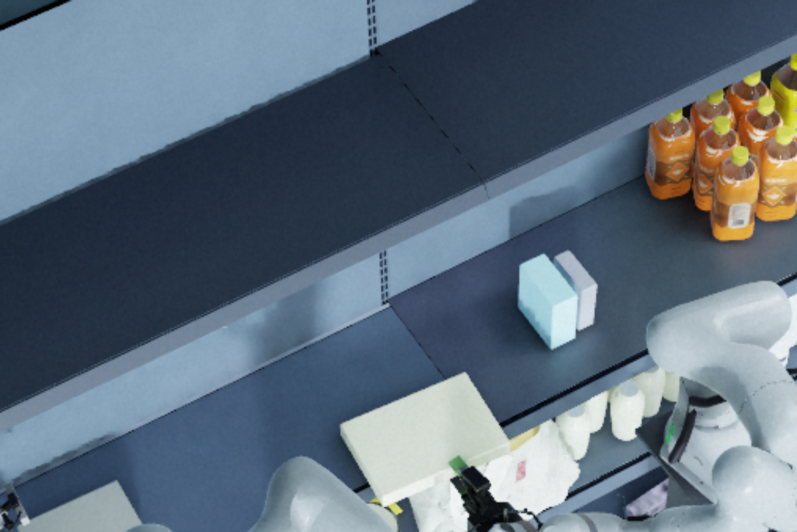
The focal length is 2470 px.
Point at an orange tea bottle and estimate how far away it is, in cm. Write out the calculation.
Pixel: (739, 203)
Edge pixels: (714, 190), (757, 196)
Apparent size = sqrt((757 - 714)^2 + (196 - 190)^2) = 43 px
Actual size ≈ 8.2 cm
Distance from the camera = focal length * actual size / apparent size = 2470 * 8.2 / 43 = 471.0 cm
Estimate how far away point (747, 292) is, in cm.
421.6
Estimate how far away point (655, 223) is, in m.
4.815
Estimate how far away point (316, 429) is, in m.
4.575
